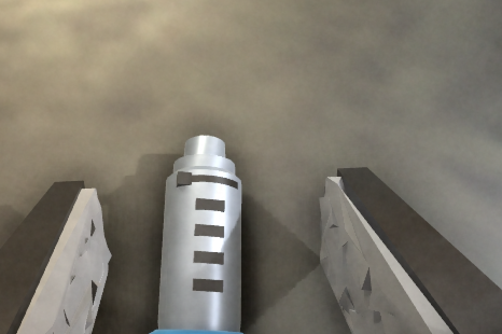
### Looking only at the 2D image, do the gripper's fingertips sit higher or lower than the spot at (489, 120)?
lower

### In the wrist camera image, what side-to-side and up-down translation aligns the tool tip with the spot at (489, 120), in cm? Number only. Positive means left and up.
(-5.2, 1.0)

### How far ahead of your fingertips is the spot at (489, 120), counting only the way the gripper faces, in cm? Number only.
2.0

